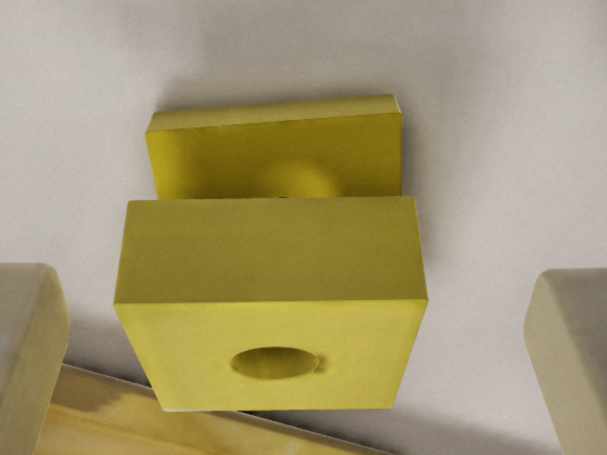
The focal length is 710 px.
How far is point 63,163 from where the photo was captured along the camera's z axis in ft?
0.495

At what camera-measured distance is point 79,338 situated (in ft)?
0.578

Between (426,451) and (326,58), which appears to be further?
(426,451)

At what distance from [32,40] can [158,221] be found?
0.049 metres

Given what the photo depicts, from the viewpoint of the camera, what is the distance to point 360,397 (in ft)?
0.481

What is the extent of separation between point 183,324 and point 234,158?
3.9 cm

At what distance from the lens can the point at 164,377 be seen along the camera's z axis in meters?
0.135

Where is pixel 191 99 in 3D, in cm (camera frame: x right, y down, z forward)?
(-2.3, -2.6, 14.4)

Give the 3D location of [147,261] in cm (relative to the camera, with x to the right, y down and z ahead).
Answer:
(-2.5, 0.6, 11.4)

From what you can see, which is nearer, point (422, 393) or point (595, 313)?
point (595, 313)

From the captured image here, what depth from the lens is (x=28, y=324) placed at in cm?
10.0

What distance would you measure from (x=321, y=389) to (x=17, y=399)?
0.209 ft

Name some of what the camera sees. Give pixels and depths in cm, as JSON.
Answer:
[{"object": "yellow block", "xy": [246, 334], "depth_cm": 11.9}]

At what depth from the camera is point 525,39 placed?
0.139 metres

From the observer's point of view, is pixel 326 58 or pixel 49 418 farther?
pixel 49 418

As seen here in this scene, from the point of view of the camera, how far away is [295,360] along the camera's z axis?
139mm

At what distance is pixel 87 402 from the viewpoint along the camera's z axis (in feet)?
0.551

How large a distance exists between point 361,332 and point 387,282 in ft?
0.040
